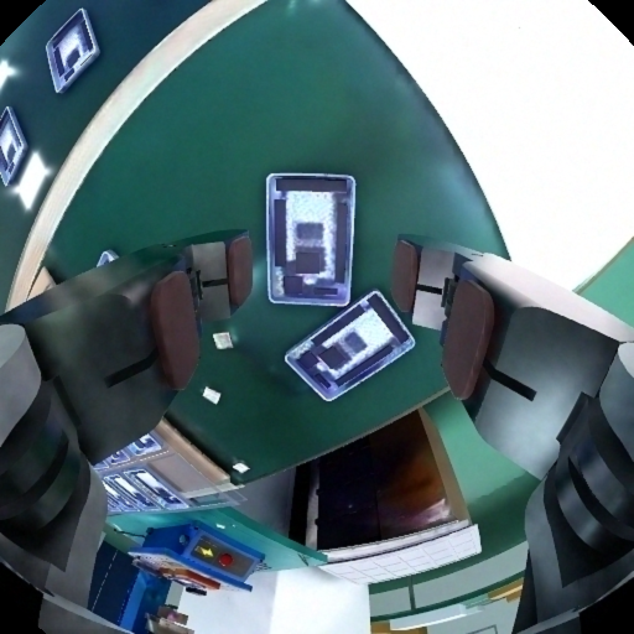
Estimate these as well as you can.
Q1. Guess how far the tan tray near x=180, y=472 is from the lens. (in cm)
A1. Depth: 31.9 cm.

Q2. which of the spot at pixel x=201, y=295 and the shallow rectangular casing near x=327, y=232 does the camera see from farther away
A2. The shallow rectangular casing near x=327, y=232 is further away.

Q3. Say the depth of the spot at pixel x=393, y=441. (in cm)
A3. Estimated at 104.0 cm.

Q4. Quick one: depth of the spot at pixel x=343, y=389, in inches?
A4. The camera is 10.3 in from the spot at pixel x=343, y=389.

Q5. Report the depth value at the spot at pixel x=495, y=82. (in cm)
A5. 14.4 cm from the camera.

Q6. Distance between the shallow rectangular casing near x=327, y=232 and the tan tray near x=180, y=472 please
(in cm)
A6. About 35.3 cm.

